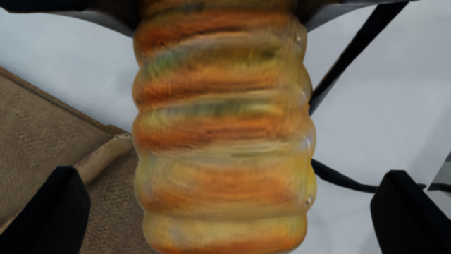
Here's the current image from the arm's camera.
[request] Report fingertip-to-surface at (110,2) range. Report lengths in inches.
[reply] 2.7
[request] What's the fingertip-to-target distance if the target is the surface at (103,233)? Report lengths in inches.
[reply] 6.7
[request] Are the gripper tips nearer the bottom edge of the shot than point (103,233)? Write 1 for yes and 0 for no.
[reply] 0
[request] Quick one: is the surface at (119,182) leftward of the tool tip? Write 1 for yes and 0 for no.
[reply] 1
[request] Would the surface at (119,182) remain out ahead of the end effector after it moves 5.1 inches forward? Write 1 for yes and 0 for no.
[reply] 0
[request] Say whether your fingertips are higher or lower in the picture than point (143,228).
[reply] higher
